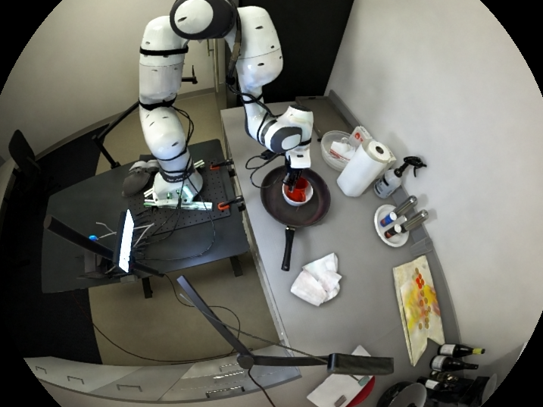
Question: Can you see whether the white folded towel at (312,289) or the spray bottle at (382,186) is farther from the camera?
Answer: The farther one is the spray bottle.

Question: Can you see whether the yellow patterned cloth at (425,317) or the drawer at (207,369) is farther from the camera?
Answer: The farther one is the drawer.

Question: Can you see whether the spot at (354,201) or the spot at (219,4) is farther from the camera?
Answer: The farther one is the spot at (354,201).

